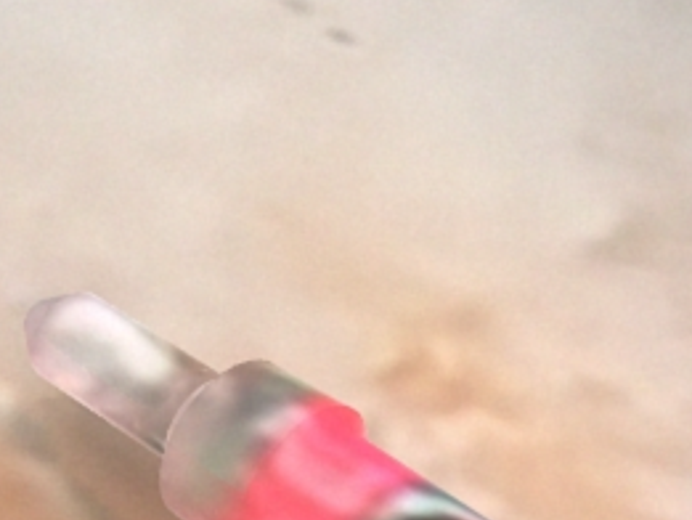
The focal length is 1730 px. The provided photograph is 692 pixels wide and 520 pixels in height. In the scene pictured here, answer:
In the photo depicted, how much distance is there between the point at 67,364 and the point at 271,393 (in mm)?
67

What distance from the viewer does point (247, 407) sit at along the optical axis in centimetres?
43.0

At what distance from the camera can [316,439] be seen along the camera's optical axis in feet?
1.395

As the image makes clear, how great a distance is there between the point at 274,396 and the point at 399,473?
1.49 inches

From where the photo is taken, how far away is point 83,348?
0.467 metres

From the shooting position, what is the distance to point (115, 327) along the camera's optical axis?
47.0 cm

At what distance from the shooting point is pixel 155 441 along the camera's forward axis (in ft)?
1.488

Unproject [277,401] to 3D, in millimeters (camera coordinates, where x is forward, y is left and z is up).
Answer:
(431, 17, -35)

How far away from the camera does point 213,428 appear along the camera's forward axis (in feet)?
1.410

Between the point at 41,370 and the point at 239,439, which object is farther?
the point at 41,370

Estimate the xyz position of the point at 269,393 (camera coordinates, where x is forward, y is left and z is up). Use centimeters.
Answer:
(43.4, 1.9, -3.4)

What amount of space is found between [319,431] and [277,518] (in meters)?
0.024

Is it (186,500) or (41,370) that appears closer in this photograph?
(186,500)

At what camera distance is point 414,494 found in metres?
0.413

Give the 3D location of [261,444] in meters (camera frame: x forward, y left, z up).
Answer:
(0.423, 0.021, -0.045)

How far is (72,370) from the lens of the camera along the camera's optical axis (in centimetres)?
46.8

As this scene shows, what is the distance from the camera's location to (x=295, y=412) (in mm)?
428

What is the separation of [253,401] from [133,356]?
0.148ft

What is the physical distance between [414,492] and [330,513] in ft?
0.069
